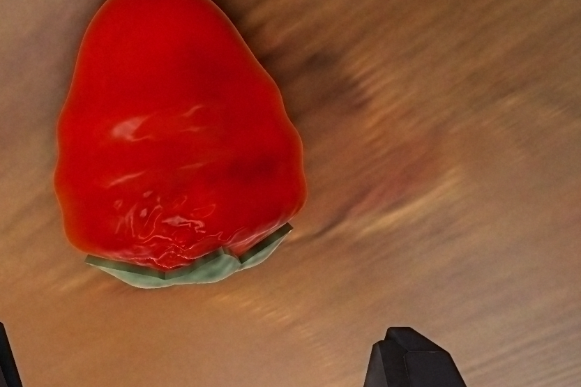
from the fingertips, is the red strawberry near (179, 200) under 2 in away
yes
Are my finger tips less than 1 in off from pixel (417, 9)?
no
distance from camera to pixel (232, 305)?
about 7.1 in
How far must the jaws travel forward to reach the level of pixel (404, 86)?
about 1.9 in
Is pixel (404, 86) left or right of the robot hand?
right
